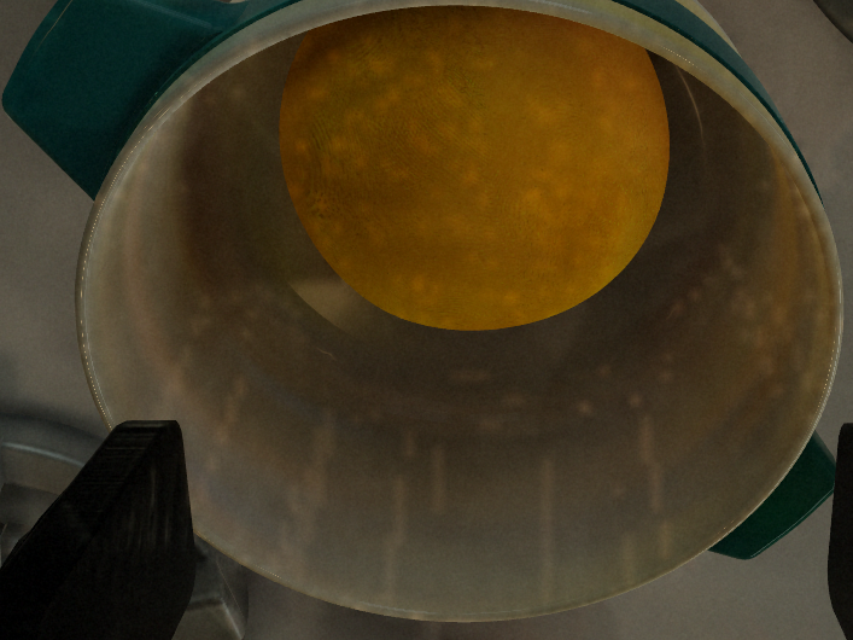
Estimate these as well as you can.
Input: So if I just push forward from here, do I pass within 3.4 centimetres of pixel (x=252, y=490)?
Options: Yes | No
Output: No
Input: Is pixel (x=602, y=465) less than 6 centimetres from where the fingers end?
Options: Yes | No
Output: No
Input: Determine the axial distance between the fingertips and pixel (x=252, y=490).
Options: 5.1 centimetres | 7.2 centimetres
Output: 7.2 centimetres
